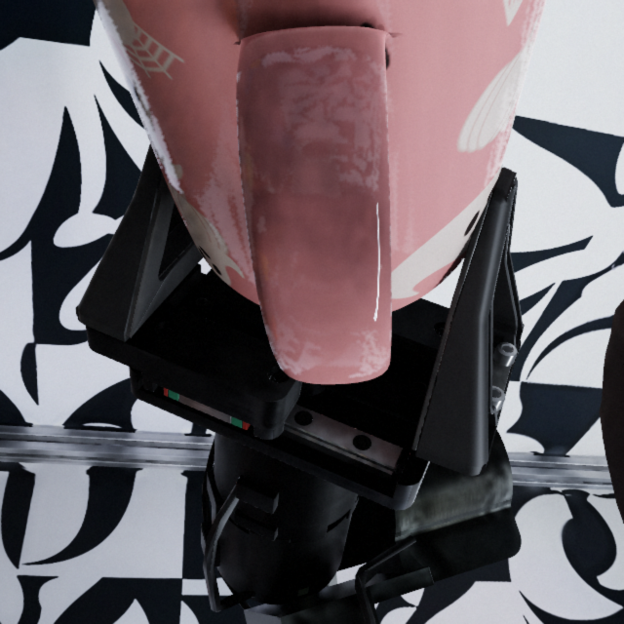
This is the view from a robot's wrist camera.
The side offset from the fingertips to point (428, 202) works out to 1 inch right.
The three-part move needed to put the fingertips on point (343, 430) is 1 inch right, 4 inches down and 5 inches forward.
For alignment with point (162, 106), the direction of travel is left.
